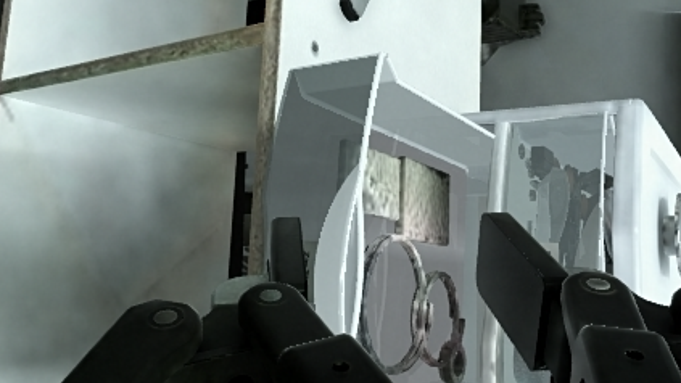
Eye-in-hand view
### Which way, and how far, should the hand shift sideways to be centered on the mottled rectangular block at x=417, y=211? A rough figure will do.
2 inches right.

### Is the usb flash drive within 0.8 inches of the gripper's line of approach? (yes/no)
No.

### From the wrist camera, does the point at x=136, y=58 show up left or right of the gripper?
Left.

